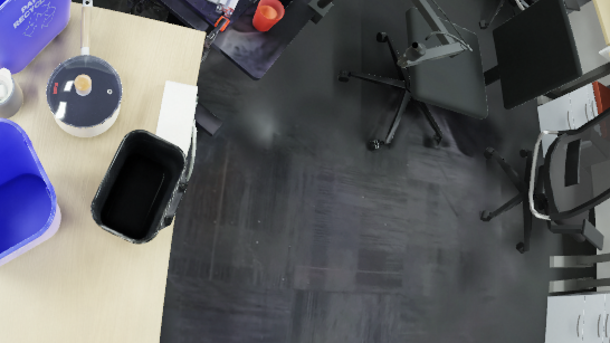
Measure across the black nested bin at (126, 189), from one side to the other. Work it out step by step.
Real span ≈ 14.1 cm
Edges: (107, 170), (178, 206)
Apparent span = √((178 - 107)² + (206 - 170)²) = 80 px
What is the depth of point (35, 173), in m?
0.84
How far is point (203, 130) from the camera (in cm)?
178.7
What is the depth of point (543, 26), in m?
1.53
